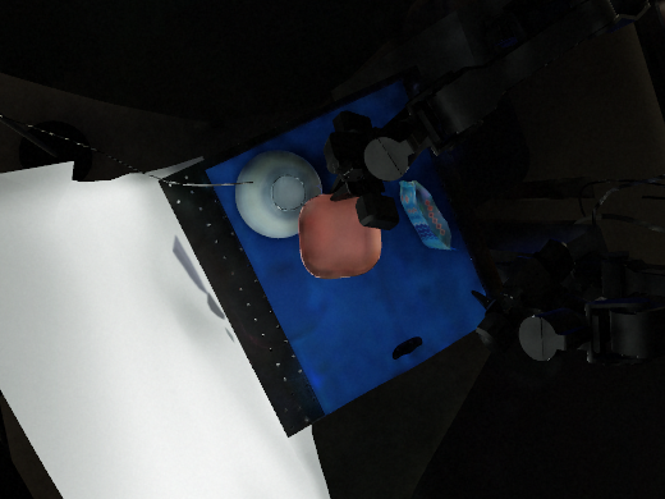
the blue packet at [425, 207] camera distance (mm) = 1010
pixel [478, 287] vs the cord at [642, 223] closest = pixel [478, 287]
closer: pixel [466, 55] or pixel [614, 24] = pixel [614, 24]
closest between pixel [308, 293] and pixel [562, 36] = pixel [562, 36]
camera depth of pixel [322, 411] (mm) = 1052
spatial distance pixel [562, 36] to the cord at [642, 223] (mm) = 882
camera range to pixel [260, 248] (mm) = 997
